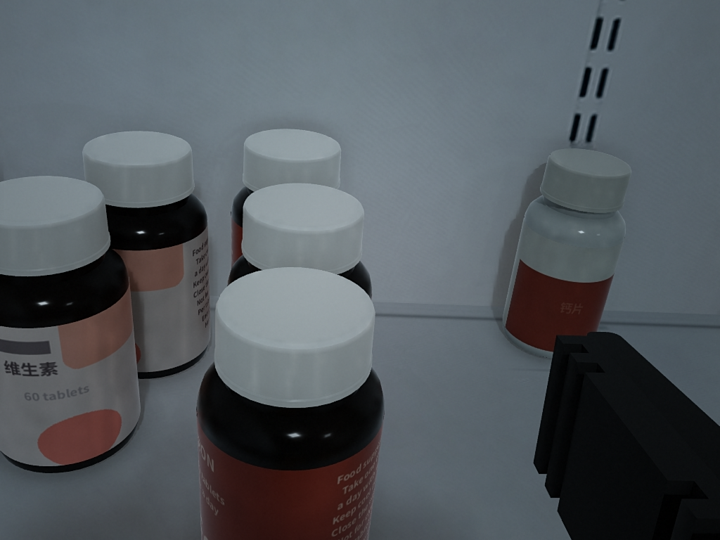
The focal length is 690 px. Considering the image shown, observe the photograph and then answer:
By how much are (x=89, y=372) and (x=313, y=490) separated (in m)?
0.112

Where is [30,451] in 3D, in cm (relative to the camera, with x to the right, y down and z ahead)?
(-12.9, 7.1, 27.1)

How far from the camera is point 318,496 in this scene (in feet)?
0.662

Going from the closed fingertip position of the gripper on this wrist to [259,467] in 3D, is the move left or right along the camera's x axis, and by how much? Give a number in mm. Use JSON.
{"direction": "left", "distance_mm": 20}

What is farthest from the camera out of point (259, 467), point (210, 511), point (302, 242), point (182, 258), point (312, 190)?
point (182, 258)

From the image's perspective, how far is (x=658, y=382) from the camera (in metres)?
0.064

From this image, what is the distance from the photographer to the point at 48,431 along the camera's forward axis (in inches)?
10.49

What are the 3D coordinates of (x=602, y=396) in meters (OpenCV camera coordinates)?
(0.021, 0.011, 0.061)

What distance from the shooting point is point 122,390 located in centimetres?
28.1

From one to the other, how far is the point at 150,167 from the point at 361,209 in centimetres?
9.5

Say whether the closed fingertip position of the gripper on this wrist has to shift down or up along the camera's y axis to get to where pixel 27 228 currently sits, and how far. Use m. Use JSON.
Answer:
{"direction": "up", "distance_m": 0.027}

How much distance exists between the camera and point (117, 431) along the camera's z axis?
0.285 meters

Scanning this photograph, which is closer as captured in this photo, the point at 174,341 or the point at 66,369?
the point at 66,369

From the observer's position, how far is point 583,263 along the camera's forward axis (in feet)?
1.151

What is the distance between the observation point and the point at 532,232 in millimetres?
361

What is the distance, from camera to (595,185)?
1.106 ft

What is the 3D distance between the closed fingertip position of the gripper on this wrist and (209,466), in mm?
147

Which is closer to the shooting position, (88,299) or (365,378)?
(365,378)

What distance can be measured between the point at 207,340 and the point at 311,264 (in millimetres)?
124

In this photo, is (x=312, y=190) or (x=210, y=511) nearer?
(x=210, y=511)

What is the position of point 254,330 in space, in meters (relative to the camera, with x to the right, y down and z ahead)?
(-0.029, 0.016, 0.188)

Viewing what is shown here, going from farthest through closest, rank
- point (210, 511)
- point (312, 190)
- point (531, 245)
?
point (531, 245) > point (312, 190) > point (210, 511)

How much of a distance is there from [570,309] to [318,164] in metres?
0.155

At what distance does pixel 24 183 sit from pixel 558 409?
0.245 m

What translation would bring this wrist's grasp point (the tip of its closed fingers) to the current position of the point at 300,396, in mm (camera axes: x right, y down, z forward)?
(-8, 22, 117)

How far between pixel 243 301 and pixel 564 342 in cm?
14.1

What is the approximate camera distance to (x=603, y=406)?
61 millimetres
